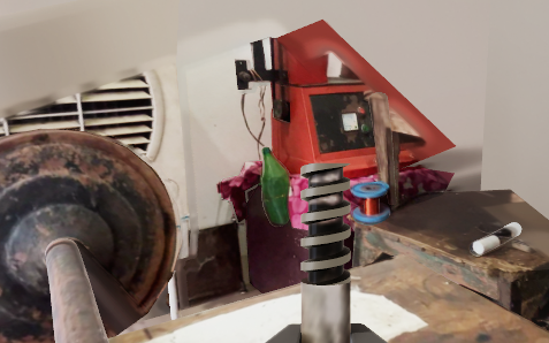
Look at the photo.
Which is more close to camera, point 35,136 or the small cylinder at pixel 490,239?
Point 35,136.
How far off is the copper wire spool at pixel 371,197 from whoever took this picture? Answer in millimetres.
1838 mm.
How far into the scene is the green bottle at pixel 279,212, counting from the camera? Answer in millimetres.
1995 mm.
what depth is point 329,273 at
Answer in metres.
0.084 m.
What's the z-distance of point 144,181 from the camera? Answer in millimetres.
987 mm.
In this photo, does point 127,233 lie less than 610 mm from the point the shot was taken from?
No.
